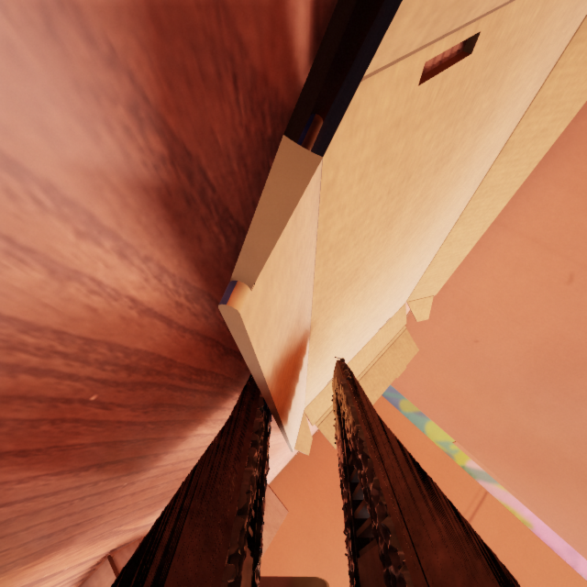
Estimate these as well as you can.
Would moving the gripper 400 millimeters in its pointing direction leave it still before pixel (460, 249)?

No

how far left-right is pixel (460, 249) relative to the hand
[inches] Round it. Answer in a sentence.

The arm's lateral step to align the jaws with pixel (460, 249) is 6 inches to the right.

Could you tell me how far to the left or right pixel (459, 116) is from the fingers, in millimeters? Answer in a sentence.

The left/right displacement of pixel (459, 116) relative to the tool tip is 53 millimeters to the right.

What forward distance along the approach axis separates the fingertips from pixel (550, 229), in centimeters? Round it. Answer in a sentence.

Depth-wise, along the approach, pixel (550, 229) lies in front of the fingers by 17 centimeters.

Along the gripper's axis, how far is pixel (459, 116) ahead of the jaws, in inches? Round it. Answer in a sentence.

For the fingertips to be even with pixel (459, 116), the arm must advance 2 inches.

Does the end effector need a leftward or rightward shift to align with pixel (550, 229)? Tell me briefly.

Relative to my fingers, pixel (550, 229) is on my right.

